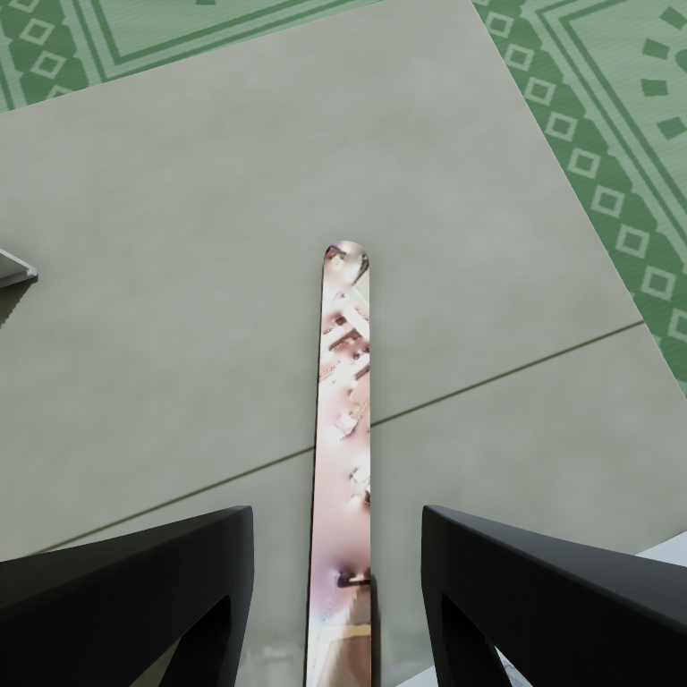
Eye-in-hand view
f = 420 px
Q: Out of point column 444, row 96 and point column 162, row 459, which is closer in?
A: Point column 162, row 459, it seems.
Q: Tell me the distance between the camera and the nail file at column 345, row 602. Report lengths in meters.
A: The nail file at column 345, row 602 sits about 0.097 m away.
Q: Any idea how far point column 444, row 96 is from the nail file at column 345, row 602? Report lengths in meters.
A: Around 0.144 m.
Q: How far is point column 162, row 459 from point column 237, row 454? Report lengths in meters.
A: Around 0.019 m, point to point.
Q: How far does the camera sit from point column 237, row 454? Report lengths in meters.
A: 0.109 m from the camera.
